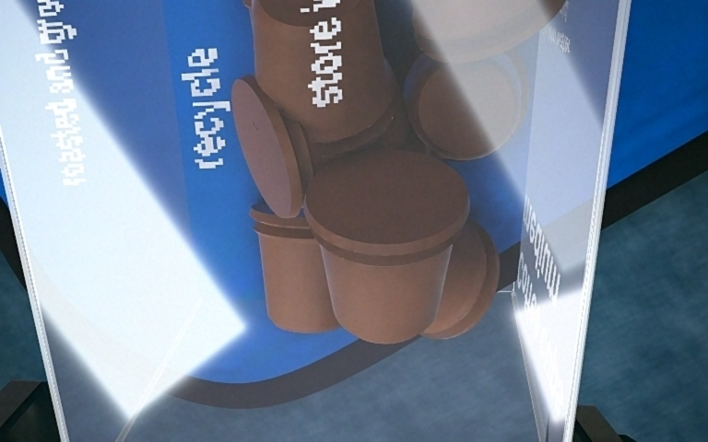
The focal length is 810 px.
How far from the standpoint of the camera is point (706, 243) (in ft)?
0.635

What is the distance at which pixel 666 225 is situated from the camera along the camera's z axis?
193 millimetres

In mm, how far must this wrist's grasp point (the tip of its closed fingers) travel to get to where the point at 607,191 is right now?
90

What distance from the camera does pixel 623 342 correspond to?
0.205m

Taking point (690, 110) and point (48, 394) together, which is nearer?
point (48, 394)

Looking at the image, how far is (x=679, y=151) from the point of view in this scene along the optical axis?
18.2cm

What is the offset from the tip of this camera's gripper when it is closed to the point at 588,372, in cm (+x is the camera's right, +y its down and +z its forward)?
(6.9, 0.1, 6.1)

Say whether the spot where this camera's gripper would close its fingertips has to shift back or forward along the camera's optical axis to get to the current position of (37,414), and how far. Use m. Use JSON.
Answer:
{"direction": "back", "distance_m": 0.020}

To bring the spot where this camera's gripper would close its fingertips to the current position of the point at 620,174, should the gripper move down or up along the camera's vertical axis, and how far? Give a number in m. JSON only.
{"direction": "up", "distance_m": 0.049}

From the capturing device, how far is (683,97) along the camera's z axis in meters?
0.178

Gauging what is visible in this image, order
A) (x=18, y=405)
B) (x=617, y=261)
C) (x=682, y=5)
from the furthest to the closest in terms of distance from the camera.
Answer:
(x=617, y=261), (x=682, y=5), (x=18, y=405)

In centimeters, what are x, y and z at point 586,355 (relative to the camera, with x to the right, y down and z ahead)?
(6.0, 3.5, 20.8)

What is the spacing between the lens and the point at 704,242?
19.3 centimetres

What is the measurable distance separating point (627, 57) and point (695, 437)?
0.344 feet

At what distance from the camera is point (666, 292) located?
0.653 feet

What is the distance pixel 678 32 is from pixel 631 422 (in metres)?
0.102

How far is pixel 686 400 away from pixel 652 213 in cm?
5.4

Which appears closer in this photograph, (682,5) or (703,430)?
(682,5)

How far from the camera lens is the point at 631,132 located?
0.596ft

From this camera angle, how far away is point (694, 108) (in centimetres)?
17.8

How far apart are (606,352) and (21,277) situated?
152mm

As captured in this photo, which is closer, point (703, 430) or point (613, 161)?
point (613, 161)

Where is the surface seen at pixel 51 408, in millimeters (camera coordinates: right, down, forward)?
(-51, 31, 135)

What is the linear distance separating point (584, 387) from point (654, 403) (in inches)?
0.74

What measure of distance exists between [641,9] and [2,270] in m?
0.171

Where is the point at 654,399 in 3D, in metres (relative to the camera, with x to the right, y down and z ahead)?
(0.078, 0.046, 0.210)

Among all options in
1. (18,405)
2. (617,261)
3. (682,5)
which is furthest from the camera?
(617,261)
